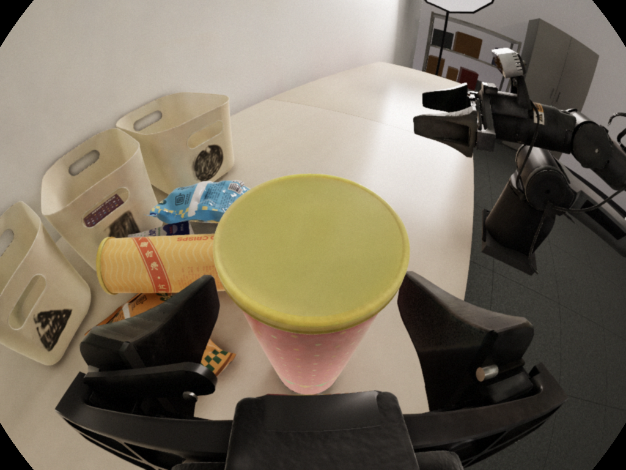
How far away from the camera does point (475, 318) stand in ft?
0.219

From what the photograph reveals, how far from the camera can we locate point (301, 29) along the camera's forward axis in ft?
2.432

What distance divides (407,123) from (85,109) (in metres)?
0.829

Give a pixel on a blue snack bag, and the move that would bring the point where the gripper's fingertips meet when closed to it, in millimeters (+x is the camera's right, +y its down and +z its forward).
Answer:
(208, 204), offset (-124, -64, 162)

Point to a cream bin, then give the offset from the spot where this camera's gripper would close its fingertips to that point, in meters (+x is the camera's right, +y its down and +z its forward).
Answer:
(39,267), offset (-0.312, 0.009, 0.040)

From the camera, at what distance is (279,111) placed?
70.3 cm

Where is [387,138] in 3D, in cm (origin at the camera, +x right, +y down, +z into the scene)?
(19.0, -24.8, 59.3)

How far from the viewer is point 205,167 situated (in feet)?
1.324

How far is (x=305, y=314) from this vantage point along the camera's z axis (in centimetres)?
6.6

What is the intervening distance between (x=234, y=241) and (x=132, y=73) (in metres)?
0.566

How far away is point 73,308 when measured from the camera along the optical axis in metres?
0.220

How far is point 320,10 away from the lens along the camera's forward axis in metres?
0.764

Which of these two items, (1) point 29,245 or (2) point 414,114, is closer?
(1) point 29,245

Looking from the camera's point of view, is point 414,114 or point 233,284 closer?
point 233,284

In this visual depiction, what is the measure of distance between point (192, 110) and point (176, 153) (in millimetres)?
211

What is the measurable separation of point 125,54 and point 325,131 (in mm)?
515

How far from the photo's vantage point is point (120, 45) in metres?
0.296

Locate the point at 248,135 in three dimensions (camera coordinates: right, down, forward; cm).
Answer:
(-16.2, -25.0, 58.4)

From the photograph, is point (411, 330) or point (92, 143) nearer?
point (411, 330)
